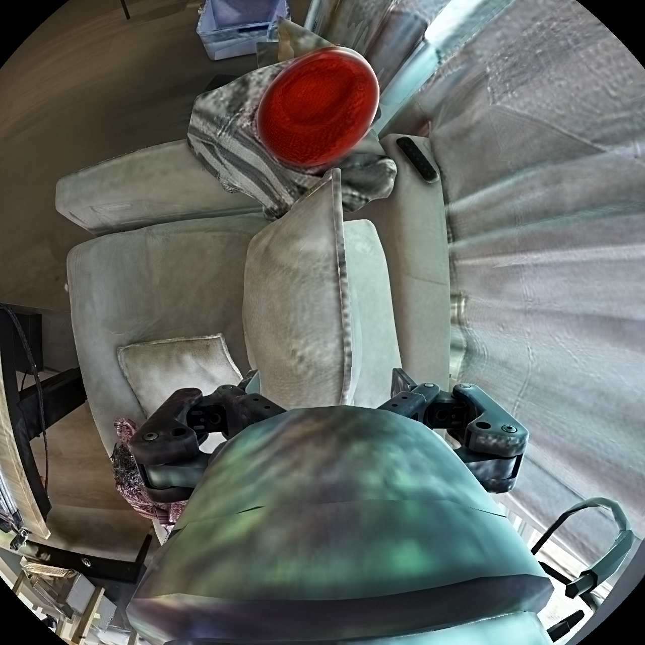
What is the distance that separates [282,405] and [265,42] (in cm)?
92.8

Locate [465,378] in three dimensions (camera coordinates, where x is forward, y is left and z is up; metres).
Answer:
(0.558, -0.315, -0.123)

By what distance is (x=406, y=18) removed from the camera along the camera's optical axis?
1.153 ft

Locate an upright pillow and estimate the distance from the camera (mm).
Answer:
[312, 277], 234 mm

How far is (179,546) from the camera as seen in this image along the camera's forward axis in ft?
0.082

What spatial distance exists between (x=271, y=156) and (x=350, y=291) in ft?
1.182

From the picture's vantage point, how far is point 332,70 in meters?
0.296

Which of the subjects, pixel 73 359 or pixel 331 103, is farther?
pixel 73 359

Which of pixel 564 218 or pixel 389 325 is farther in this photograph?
pixel 389 325

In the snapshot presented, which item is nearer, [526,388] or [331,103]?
[331,103]

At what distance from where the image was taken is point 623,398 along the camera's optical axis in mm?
209

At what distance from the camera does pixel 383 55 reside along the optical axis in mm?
497

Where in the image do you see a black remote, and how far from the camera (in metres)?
(414, 153), 0.437 metres

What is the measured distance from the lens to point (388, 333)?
1.490ft

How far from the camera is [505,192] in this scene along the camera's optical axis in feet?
1.139

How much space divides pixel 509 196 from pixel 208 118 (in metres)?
0.532

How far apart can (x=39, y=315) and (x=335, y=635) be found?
1.336m

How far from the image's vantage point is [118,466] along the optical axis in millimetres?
498

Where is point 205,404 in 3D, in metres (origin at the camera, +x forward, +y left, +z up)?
(0.124, 0.056, -0.040)
